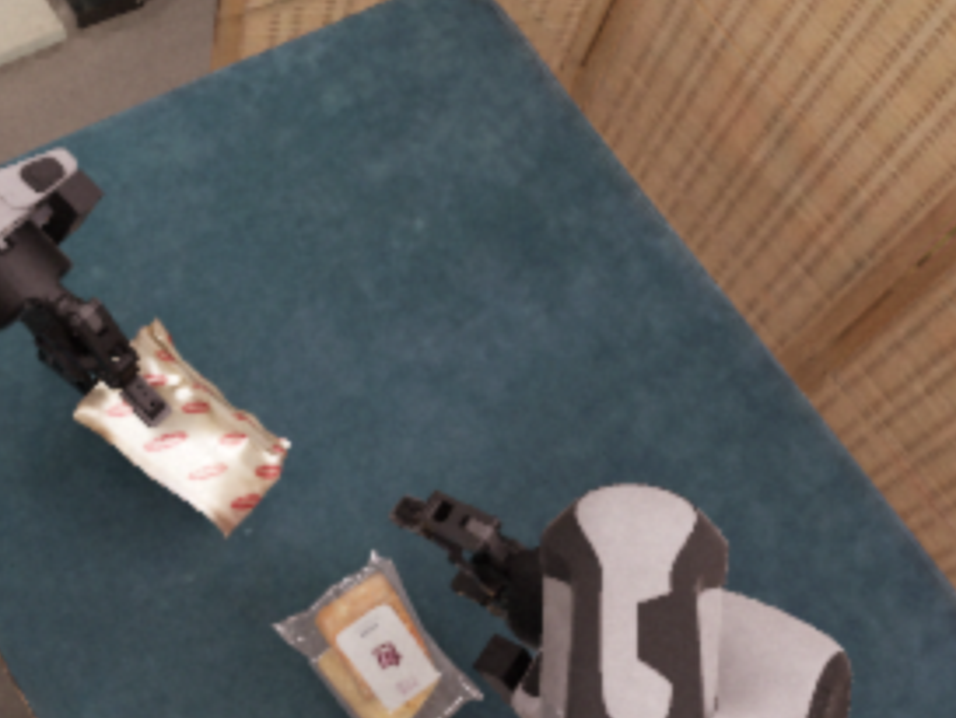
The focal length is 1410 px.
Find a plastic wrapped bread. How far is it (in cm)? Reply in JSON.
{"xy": [358, 656], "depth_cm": 107.0}
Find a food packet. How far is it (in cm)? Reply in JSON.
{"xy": [180, 457], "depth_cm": 103.8}
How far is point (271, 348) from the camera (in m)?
1.214
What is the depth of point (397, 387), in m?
1.219
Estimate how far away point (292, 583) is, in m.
1.131
